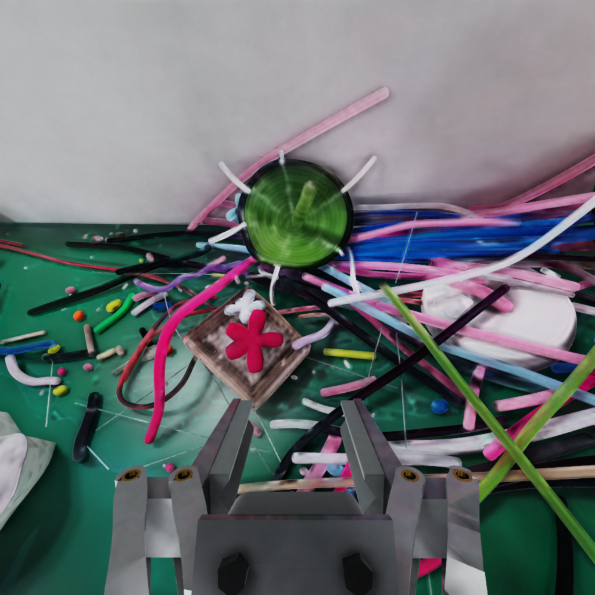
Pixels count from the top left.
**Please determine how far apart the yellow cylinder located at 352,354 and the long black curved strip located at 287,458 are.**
0.104 m

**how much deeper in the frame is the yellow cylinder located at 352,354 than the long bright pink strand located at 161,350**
0.037 m

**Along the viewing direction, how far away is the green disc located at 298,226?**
0.316 m

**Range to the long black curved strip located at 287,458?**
0.229 m

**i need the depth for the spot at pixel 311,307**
0.301 m

